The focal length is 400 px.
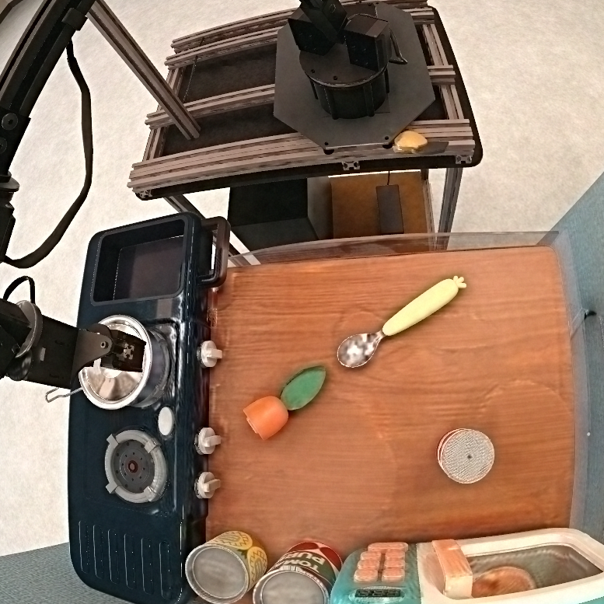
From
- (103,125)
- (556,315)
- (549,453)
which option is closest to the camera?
(549,453)

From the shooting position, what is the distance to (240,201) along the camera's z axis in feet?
2.456

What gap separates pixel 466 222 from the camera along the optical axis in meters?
1.113

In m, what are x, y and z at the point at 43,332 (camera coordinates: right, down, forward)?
(-0.172, 0.021, 0.226)

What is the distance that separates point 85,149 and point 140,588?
426 millimetres

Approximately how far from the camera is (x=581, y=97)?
44.10 inches

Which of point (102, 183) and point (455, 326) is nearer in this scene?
point (455, 326)

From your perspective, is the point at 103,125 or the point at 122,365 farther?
the point at 103,125

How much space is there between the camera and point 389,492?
1.149 ft

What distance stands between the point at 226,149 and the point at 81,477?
1.472 ft

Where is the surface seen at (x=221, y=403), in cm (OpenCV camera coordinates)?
(-8.5, 11.1, 41.6)

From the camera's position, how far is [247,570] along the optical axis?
30.6cm

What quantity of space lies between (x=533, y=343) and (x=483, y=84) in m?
1.299

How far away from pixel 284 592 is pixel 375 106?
500mm

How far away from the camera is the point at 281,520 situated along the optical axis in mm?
365

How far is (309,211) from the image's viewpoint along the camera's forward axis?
0.730 m

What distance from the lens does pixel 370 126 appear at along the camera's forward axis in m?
0.422
